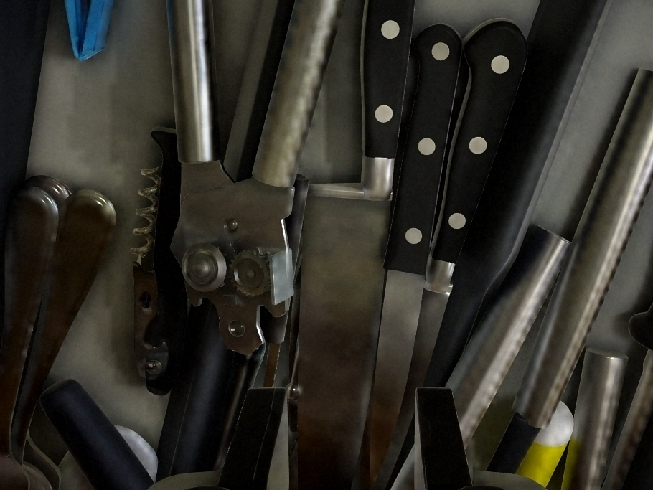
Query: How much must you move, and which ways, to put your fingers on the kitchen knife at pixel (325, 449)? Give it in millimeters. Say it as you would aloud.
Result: Left by seventeen millimetres, then down by one hundred twenty-two millimetres, then forward by two hundred twenty-three millimetres
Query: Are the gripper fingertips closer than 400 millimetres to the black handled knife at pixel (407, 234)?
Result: Yes
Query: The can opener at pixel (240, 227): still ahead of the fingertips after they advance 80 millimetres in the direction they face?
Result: Yes
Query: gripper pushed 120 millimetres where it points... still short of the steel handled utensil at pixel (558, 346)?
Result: Yes
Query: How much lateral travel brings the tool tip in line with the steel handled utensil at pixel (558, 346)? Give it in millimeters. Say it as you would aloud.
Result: Right by eighty-five millimetres
